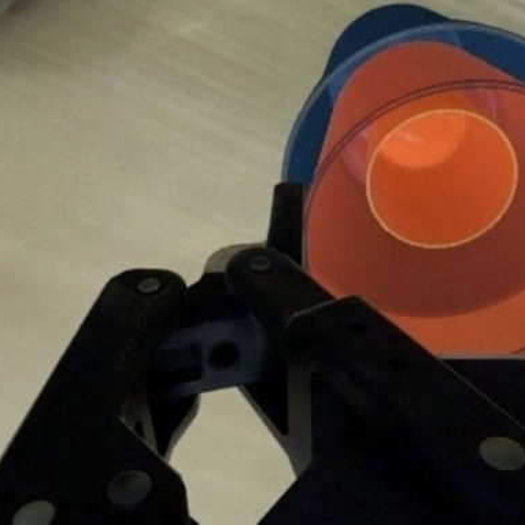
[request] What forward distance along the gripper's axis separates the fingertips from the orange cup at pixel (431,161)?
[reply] Roughly 6.4 cm ahead of the tips.
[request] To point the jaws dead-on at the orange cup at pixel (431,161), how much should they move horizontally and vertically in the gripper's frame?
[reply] The gripper should go 0.6 cm to the right and 1.4 cm down.
